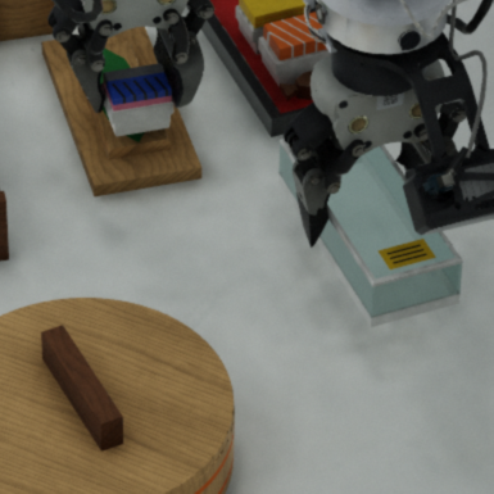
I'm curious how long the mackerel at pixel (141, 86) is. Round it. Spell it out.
Four centimetres.

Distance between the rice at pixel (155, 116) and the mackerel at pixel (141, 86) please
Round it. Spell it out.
Two centimetres.

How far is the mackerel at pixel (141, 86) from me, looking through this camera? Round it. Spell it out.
Two hundred seven centimetres.

